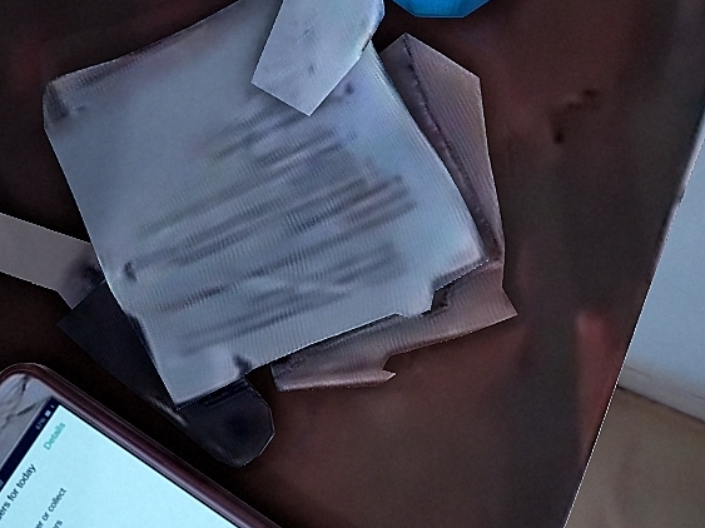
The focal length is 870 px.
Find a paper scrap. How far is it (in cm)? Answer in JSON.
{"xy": [307, 69], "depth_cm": 27.4}
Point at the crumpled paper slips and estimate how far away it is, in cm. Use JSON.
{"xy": [356, 232], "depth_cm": 27.8}
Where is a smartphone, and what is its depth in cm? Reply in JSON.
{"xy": [56, 511], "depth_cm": 27.1}
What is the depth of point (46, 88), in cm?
29.1
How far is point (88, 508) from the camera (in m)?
0.271
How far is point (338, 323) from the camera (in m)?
0.268
